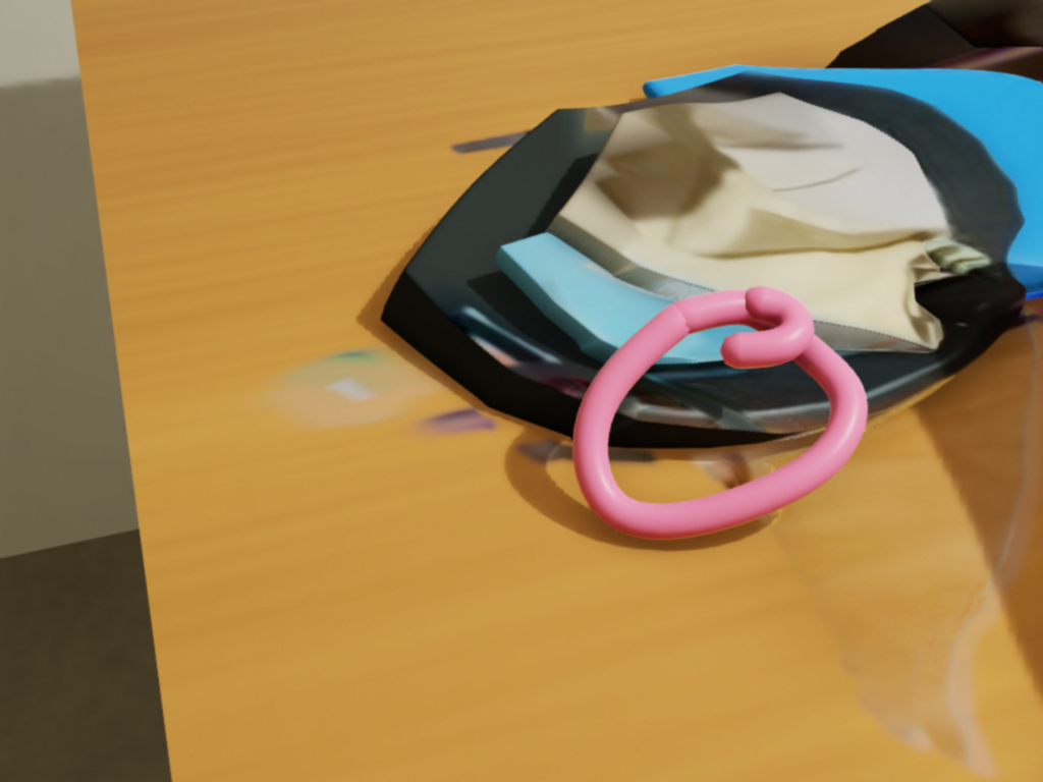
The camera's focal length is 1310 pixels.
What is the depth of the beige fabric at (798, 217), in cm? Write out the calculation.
True size ~ 15.0 cm
Opposite edges: (596, 158), (927, 255)
Size in pixels = sqrt((927 - 596)**2 + (255 - 158)**2) = 345 px
Depth = focal length * true size / size in pixels = 1310 * 15.0 / 345 = 57.0 cm
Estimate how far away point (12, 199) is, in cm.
131.3
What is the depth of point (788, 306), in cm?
45.2
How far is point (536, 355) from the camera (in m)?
0.51
